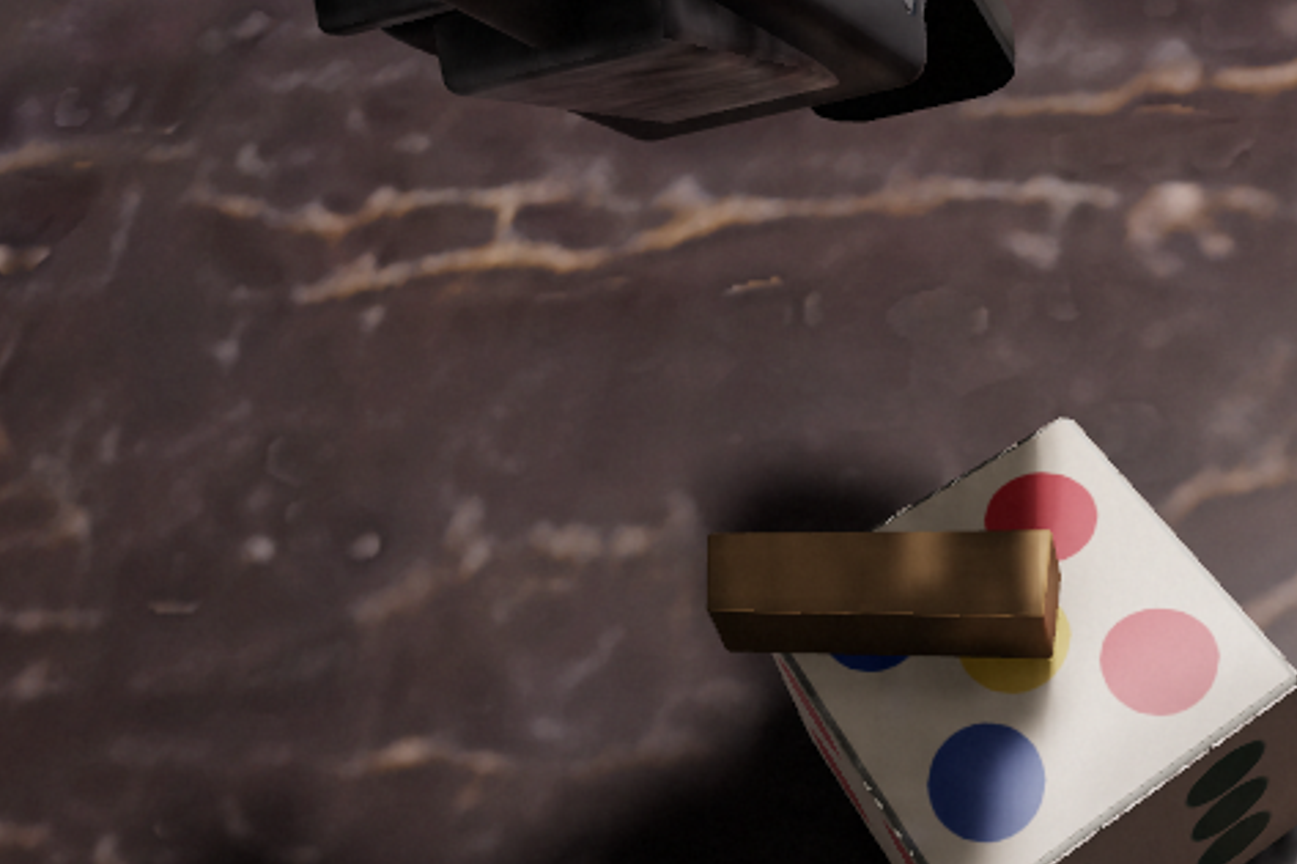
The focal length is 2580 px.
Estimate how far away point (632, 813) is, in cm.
41.9
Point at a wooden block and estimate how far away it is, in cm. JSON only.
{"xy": [788, 582], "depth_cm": 35.4}
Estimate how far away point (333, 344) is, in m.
0.487
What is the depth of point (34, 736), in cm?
46.0
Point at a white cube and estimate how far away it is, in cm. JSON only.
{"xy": [1084, 772], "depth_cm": 34.4}
